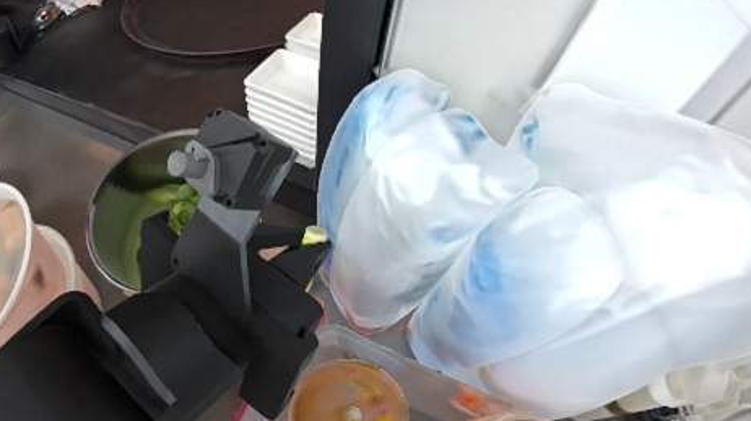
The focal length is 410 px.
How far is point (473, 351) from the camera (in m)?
0.245
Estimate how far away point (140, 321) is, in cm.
12.4
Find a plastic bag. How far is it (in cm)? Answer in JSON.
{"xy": [509, 306], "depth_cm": 19.9}
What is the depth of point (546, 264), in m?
0.174
